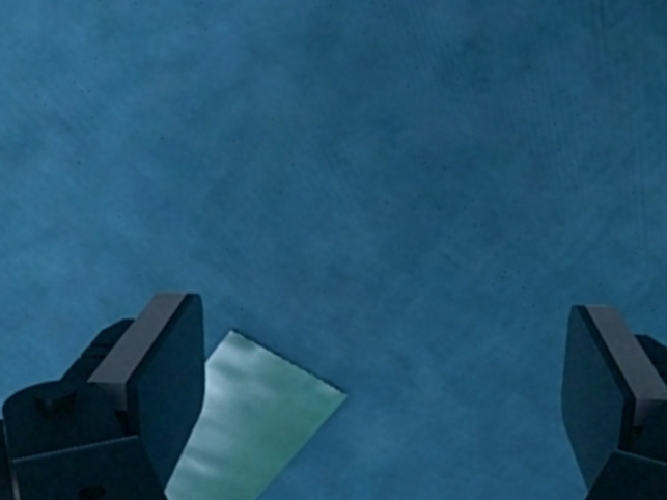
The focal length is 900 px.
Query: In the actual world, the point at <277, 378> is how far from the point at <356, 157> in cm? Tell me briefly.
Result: About 8.4 cm.
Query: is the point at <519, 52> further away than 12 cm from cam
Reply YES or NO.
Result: YES
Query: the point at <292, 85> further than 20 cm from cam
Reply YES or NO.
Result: YES
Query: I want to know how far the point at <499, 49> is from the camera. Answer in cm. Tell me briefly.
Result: I'd say 28.0 cm.
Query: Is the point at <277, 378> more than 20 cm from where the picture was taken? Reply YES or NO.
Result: YES
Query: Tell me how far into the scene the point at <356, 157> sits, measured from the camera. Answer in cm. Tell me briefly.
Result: It's about 29.4 cm away.
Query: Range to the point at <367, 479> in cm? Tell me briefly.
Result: 33.1 cm, roughly.
